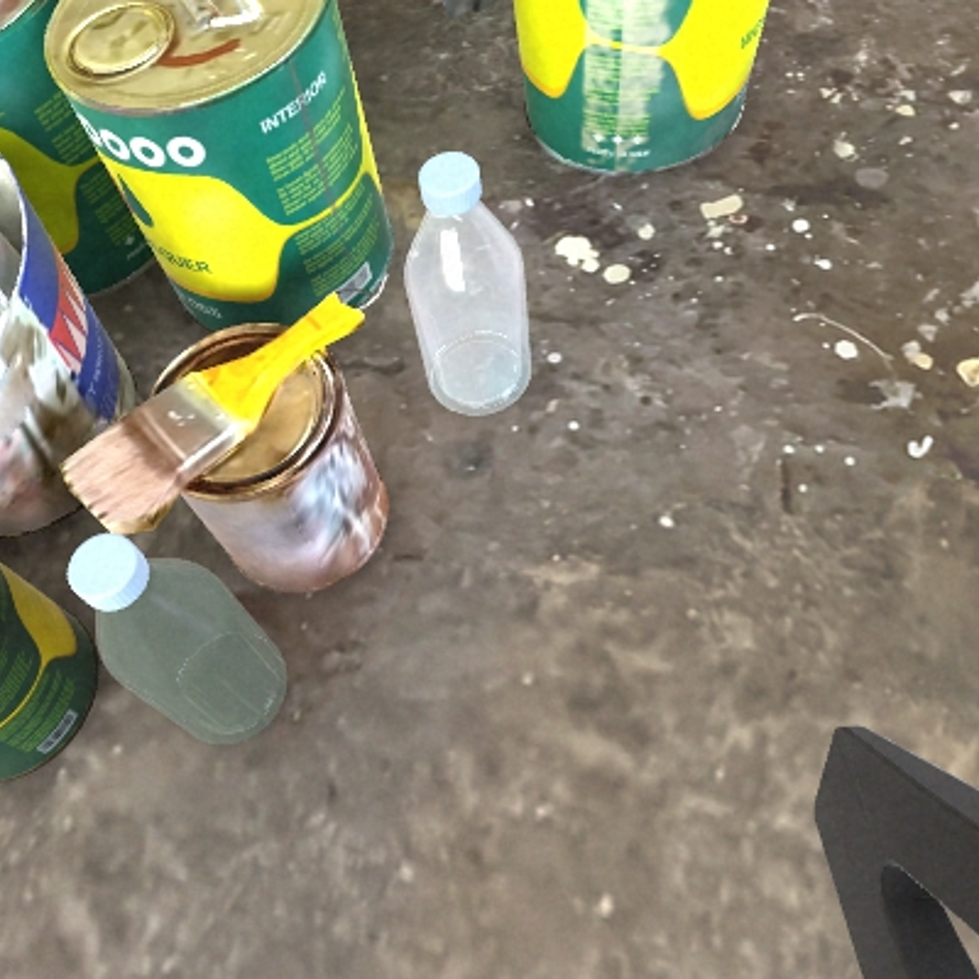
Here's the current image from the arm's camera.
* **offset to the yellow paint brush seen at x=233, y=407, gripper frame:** left by 7.7cm, down by 10.7cm, forward by 35.7cm
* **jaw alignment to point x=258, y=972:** left by 6.8cm, down by 36.2cm
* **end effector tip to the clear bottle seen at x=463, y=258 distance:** 42.7cm
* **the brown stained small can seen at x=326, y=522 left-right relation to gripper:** left
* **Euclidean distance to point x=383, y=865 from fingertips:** 41.9cm
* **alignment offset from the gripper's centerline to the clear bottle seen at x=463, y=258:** right by 4.1cm, down by 5.0cm
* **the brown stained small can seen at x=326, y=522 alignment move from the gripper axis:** left by 3.4cm, down by 17.9cm
